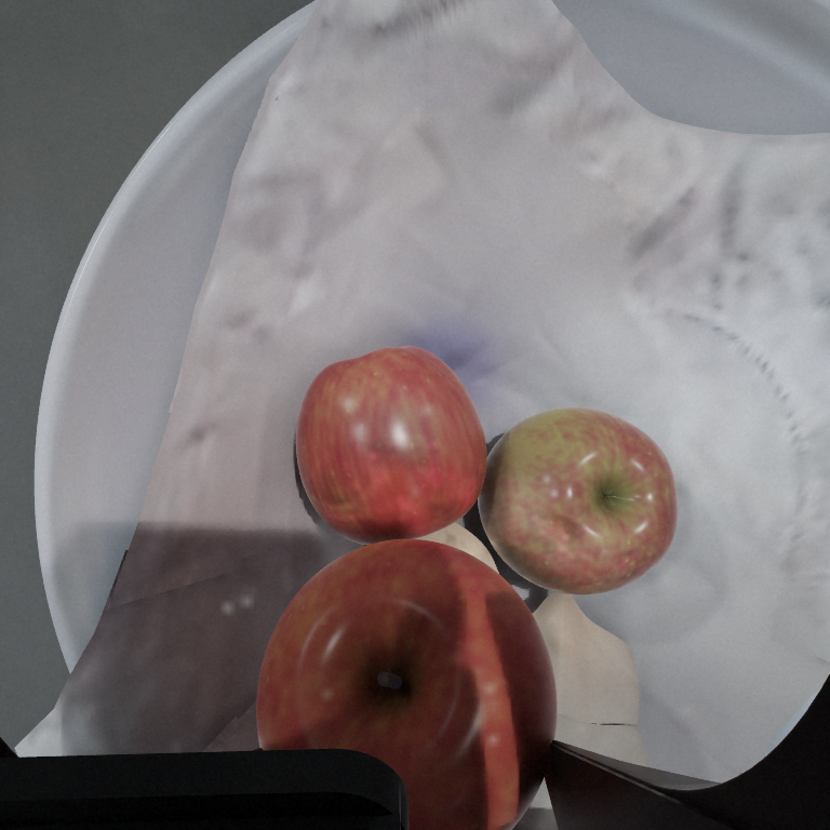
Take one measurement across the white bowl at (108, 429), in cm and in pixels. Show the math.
Physical span ≈ 3.8 cm
Edges: (68, 292), (187, 334)
Span in pixels = √((187 − 68)² + (334 − 292)²) = 126 px
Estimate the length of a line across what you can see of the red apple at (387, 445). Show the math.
Physical span ≈ 7.0 cm
Edges: (299, 472), (479, 419)
Span in pixels = √((479 − 299)² + (472 − 419)²) = 188 px
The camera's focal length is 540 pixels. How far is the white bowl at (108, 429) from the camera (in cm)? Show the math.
Depth = focal length × physical span / span in pixels = 540 × 3.8 / 126 = 16.3 cm
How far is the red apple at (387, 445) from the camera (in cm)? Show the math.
Depth = focal length × physical span / span in pixels = 540 × 7.0 / 188 = 20.1 cm
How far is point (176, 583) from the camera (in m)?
0.182
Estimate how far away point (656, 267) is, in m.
0.227
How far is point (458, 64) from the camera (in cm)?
17.7
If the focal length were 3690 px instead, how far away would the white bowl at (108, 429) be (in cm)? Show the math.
Depth = focal length × physical span / span in pixels = 3690 × 3.8 / 126 = 111.3 cm
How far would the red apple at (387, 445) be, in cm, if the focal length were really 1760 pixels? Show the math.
Depth = focal length × physical span / span in pixels = 1760 × 7.0 / 188 = 65.5 cm
